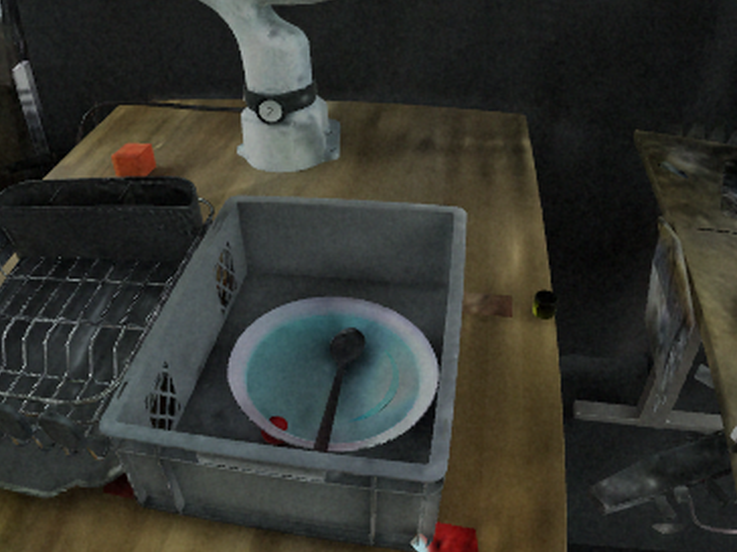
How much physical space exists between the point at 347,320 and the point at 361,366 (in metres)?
0.078

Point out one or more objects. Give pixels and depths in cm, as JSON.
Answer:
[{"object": "plate", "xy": [282, 350], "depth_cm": 73.9}, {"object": "dish rack cutlery box", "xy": [144, 227], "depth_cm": 77.4}]

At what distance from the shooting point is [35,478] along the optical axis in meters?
0.589

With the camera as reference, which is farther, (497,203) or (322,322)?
(497,203)

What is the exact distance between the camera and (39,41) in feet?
4.607

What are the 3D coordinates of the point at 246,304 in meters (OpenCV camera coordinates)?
(-0.154, 0.035, 0.825)

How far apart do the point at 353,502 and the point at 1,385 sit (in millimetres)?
447

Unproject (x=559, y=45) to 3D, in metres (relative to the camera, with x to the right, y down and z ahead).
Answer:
(0.401, -0.477, 1.285)

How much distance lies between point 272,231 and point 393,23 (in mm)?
688

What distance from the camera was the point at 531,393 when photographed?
71.3 centimetres

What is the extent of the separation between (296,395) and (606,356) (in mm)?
1334

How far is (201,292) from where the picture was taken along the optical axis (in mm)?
716

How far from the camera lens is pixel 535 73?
131.8 centimetres

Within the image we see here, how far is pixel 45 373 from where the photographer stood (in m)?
0.670

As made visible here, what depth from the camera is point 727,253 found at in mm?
936

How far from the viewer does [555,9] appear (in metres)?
1.238

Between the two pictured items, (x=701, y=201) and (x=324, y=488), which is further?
(x=701, y=201)

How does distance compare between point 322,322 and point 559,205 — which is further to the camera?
point 559,205
